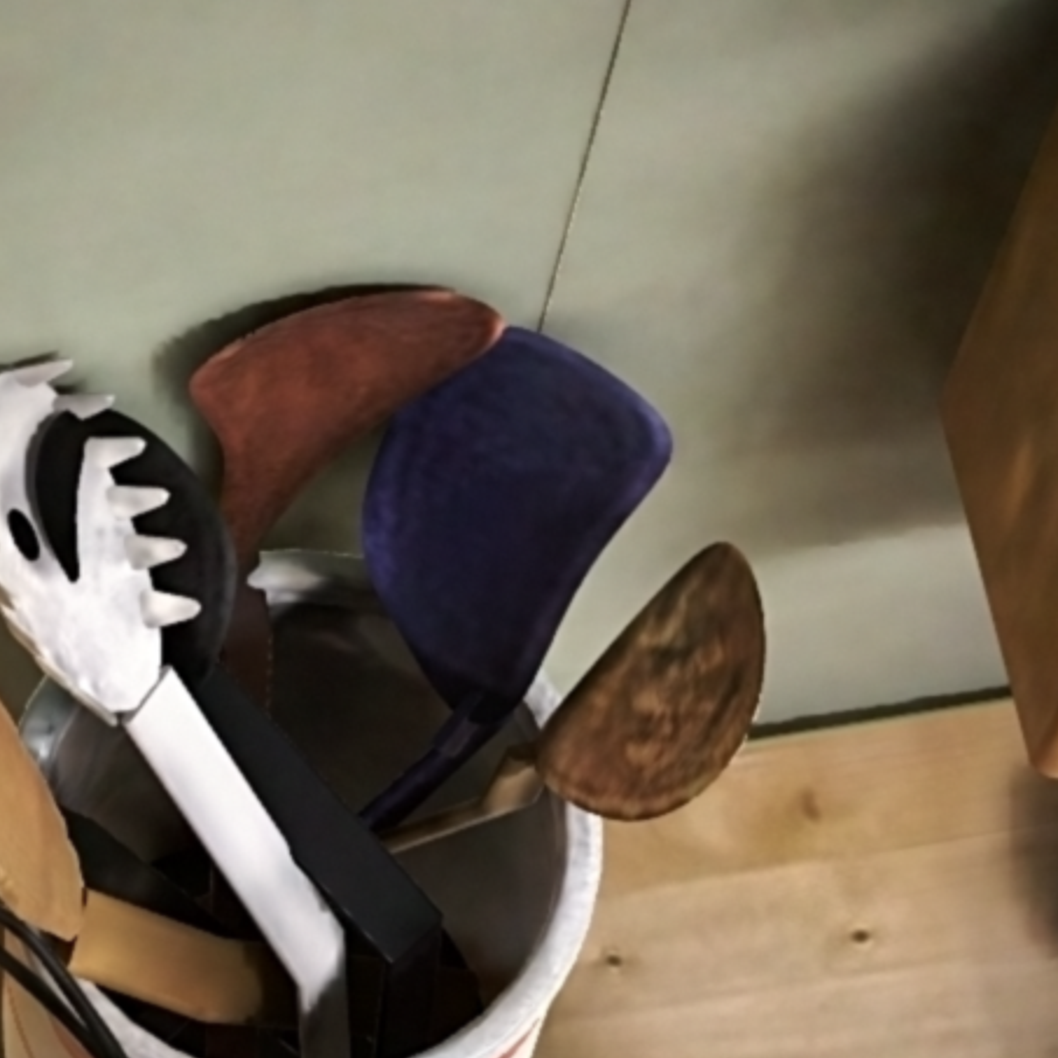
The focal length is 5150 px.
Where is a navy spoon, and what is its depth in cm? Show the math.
Position in the image: (468, 580)
Edge pixels: (362, 523), (553, 639)
Span in pixels = sqrt((553 - 362)**2 + (639 - 523)**2) = 223 px
Actual span ~ 5.1 cm
Depth = focal length * actual span / span in pixels = 5150 * 5.1 / 223 = 117.8 cm
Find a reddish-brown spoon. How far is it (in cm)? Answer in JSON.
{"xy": [288, 402], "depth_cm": 114.8}
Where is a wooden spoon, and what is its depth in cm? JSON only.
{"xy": [664, 743], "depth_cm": 114.5}
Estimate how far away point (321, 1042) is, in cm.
123.4
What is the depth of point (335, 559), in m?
1.225
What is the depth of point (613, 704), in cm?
117.6
